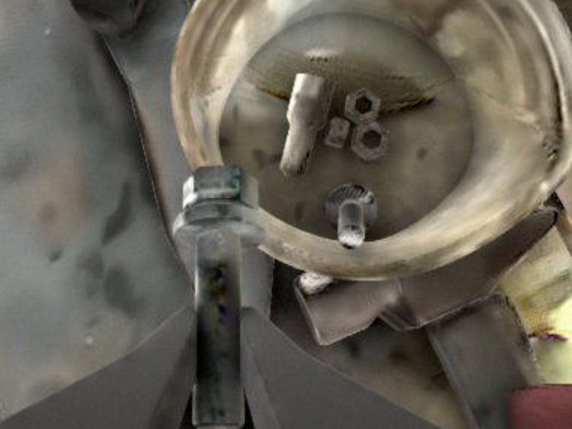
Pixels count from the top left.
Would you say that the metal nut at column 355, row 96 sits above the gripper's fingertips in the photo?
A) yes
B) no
A) yes

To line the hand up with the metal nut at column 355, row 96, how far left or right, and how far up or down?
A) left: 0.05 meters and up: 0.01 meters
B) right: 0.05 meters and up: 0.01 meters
B) right: 0.05 meters and up: 0.01 meters

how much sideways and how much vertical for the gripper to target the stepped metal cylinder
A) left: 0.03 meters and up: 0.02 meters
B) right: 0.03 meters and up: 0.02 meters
B) right: 0.03 meters and up: 0.02 meters

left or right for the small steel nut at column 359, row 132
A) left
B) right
B) right

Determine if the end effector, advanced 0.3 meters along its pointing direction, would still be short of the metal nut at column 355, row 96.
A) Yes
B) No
B) No

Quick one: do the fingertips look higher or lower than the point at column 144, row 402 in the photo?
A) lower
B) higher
B) higher

